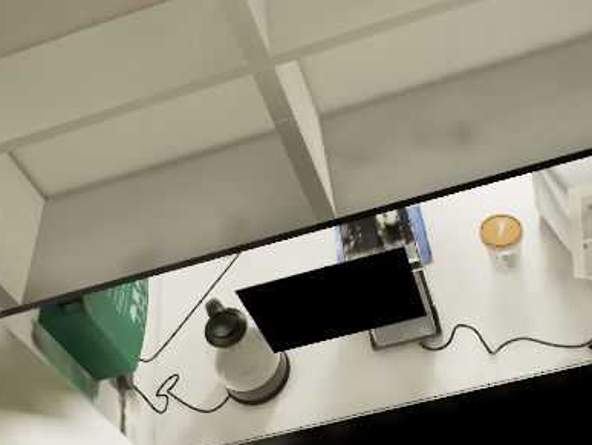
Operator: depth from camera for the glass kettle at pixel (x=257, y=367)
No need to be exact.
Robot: About 1.7 meters.
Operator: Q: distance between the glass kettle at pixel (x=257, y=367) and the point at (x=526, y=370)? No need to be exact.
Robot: About 0.6 meters.
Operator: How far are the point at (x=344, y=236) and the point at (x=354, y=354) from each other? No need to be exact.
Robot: About 0.3 meters.
